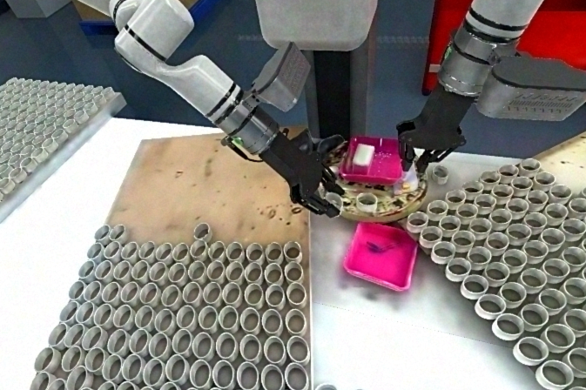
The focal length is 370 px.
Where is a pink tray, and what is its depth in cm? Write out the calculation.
Position in the image: (360, 262)
Opposite edges: (351, 243), (413, 265)
Apparent span = √((413 - 351)² + (265 - 243)²) = 66 px
Real span ≈ 10.1 cm
Depth = focal length · real span / apparent span = 370 · 10.1 / 66 = 56.6 cm
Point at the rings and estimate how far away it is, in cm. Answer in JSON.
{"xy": [522, 290], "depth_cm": 49.9}
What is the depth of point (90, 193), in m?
0.828
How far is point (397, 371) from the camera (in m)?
0.497
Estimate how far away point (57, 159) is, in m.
0.897
